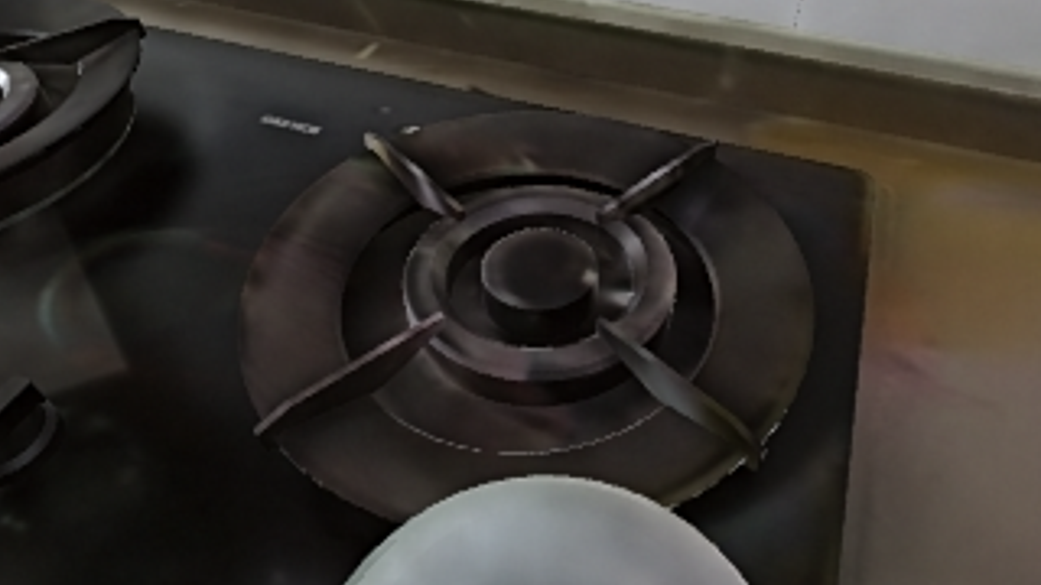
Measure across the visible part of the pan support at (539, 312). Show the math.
Physical span: about 24.7 cm
Endpoints: (237, 331), (813, 296)
Span in pixels = sqrt((813 - 237)^2 + (331 - 296)^2) = 577 px
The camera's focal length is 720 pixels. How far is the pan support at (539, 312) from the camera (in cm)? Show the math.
Depth = focal length * physical span / span in pixels = 720 * 24.7 / 577 = 30.8 cm
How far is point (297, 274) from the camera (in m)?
0.330
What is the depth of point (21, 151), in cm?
38.6
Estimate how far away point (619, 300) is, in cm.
35.8
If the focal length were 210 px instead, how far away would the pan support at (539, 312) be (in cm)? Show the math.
Depth = focal length * physical span / span in pixels = 210 * 24.7 / 577 = 9.0 cm
